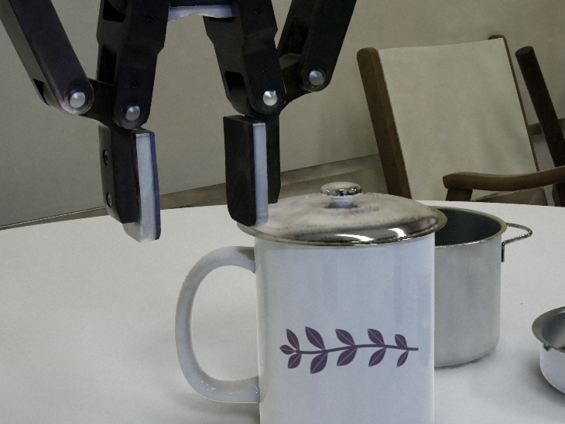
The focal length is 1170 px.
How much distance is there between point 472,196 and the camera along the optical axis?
2.174 metres

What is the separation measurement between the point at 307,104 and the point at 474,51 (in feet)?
1.283

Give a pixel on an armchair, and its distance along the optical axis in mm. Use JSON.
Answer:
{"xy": [483, 138], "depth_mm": 2216}

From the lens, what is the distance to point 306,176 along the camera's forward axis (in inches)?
80.86

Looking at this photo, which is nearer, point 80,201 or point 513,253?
point 513,253

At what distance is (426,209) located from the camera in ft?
1.730

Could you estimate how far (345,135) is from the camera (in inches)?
82.97

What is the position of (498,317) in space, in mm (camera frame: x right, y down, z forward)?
(117, 57, 635)

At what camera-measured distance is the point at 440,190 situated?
2.085 m

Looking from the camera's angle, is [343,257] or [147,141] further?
[343,257]

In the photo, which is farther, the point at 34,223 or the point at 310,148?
the point at 310,148

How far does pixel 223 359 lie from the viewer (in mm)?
639

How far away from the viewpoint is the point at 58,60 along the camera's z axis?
358mm

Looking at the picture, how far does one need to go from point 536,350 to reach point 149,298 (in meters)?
0.253

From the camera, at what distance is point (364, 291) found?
0.493 meters

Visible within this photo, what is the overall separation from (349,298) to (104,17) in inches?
6.75

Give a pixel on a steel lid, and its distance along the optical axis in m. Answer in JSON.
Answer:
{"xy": [330, 219], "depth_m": 0.503}

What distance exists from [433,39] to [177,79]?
0.592 meters

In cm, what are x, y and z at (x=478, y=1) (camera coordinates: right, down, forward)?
(38.3, -41.0, 228.1)
